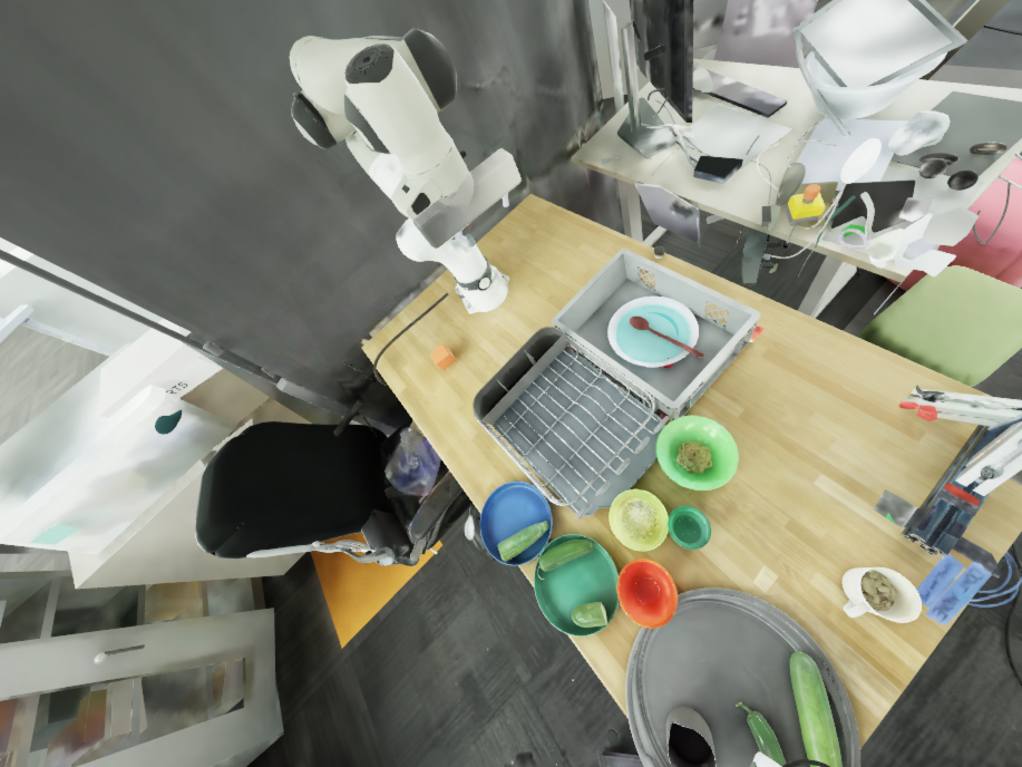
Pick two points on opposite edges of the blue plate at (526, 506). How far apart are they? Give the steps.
Real span ≈ 18.4 cm
Edge pixels: (480, 523), (552, 523)
Span in pixels = 552 − 480 = 72 px
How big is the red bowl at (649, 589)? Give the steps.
Real span ≈ 11.3 cm
Edge pixels: (626, 614), (668, 572)
Span in pixels = √((668 − 626)² + (614 − 572)²) = 59 px
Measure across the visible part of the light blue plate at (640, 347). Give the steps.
Real span ≈ 22.9 cm
Edge pixels: (607, 331), (698, 331)
Span in pixels = 698 − 607 = 91 px
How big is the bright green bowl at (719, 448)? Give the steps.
Real span ≈ 15.6 cm
Edge pixels: (697, 416), (697, 490)
Span in pixels = 490 − 416 = 74 px
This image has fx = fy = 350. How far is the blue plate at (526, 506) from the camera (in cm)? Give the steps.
Distance = focal length × real span ÷ span in pixels = 350 × 18.4 ÷ 72 = 89.4 cm
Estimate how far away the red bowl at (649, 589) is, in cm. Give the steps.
Distance = focal length × real span ÷ span in pixels = 350 × 11.3 ÷ 59 = 67.0 cm
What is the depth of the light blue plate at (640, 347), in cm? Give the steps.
Distance = focal length × real span ÷ span in pixels = 350 × 22.9 ÷ 91 = 88.1 cm
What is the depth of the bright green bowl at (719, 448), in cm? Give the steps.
Distance = focal length × real span ÷ span in pixels = 350 × 15.6 ÷ 74 = 73.8 cm
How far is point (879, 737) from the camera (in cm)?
100.7
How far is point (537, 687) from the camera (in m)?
1.316
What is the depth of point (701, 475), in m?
0.782
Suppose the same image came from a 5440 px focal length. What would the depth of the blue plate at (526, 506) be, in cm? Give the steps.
Distance = focal length × real span ÷ span in pixels = 5440 × 18.4 ÷ 72 = 1390.2 cm
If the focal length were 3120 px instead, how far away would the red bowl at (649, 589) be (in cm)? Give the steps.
Distance = focal length × real span ÷ span in pixels = 3120 × 11.3 ÷ 59 = 597.6 cm
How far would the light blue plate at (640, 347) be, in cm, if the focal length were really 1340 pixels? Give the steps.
Distance = focal length × real span ÷ span in pixels = 1340 × 22.9 ÷ 91 = 337.2 cm
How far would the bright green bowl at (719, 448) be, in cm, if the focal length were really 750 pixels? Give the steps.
Distance = focal length × real span ÷ span in pixels = 750 × 15.6 ÷ 74 = 158.1 cm
